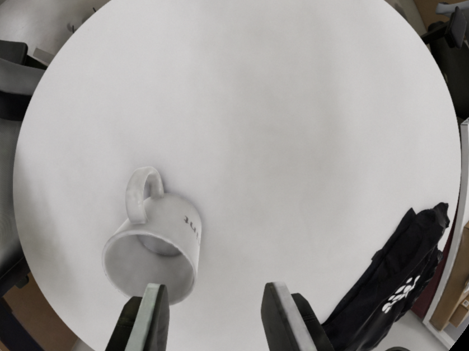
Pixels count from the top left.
Looking down the gripper's axis, how far ahead of the tips is the white mug?
I'd say 16.3 centimetres.
To reach pixel (339,29), how far do I go left or right, up or down, forward or back?
17.5 centimetres right, 19.8 centimetres up and 17.8 centimetres forward.
Should you shift left or right to be lined up with the white mug?
I'm going with left.
Do you know how far the fingertips are from pixel (215,118)?
About 18.9 centimetres straight-line.
